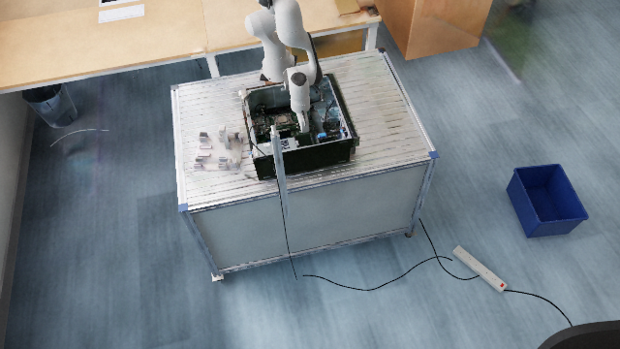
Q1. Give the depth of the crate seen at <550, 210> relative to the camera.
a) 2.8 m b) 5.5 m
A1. a

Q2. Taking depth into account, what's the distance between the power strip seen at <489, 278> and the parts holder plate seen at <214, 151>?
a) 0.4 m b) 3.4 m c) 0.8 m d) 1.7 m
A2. d

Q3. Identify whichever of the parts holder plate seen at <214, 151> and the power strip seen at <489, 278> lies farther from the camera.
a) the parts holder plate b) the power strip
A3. b

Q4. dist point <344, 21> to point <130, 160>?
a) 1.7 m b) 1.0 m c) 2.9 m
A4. a

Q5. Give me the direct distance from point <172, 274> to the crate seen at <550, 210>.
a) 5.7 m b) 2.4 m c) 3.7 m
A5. b

